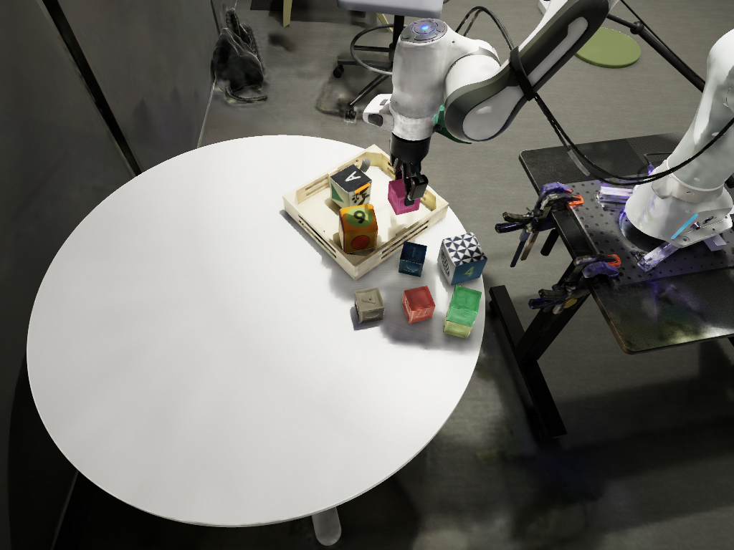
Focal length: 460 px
(1) Pixel (520,361) nearer to the lens than the pink cube at (396,205)?
[A] No
[B] Yes
Solution: [A]
(2) Range to pixel (468,484)?
[A] 295 cm
[B] 151 cm
[C] 574 cm
Solution: [B]
(3) From this vantage point, how far off is the chair at (427,5)?
[A] 347 cm
[B] 211 cm
Solution: [B]
(4) Quick one: depth of the black bag at (230,90)?
[A] 145 cm
[B] 82 cm
[C] 460 cm
[D] 258 cm
Solution: [D]
